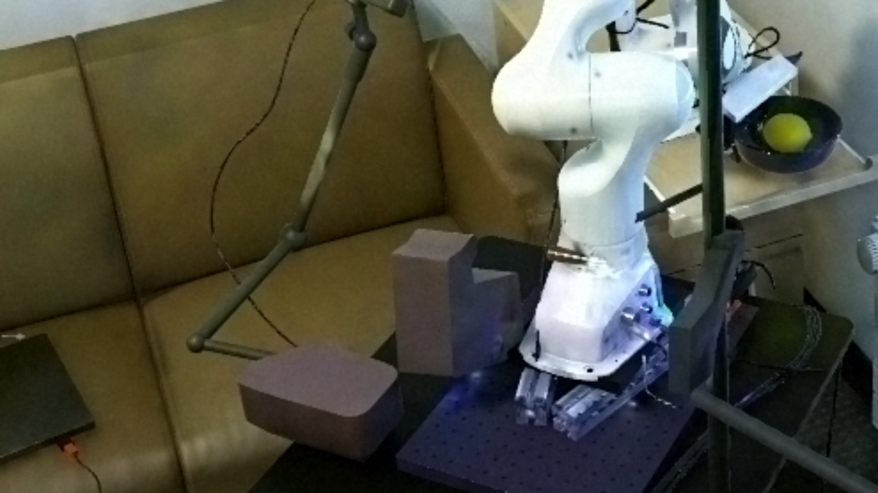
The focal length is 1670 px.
Question: Roughly how long would you say the rounded block at <346, 417> is? Report lengths in feet.
Answer: roughly 0.7 ft

Question: the rounded block at <346, 417> how wide
Report lengths in feet.
Answer: roughly 0.4 ft

Question: In the real world, how wide is the angular block at <435, 307>? Report lengths in feet.
Answer: roughly 0.5 ft

